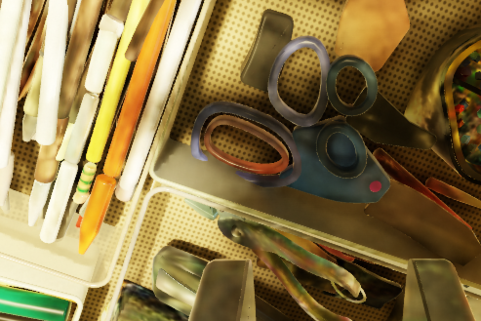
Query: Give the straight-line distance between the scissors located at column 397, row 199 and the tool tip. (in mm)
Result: 238mm
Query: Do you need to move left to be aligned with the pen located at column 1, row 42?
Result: yes
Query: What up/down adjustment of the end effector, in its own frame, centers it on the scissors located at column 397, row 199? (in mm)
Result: 98mm down
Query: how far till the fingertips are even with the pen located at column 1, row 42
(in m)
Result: 0.178m
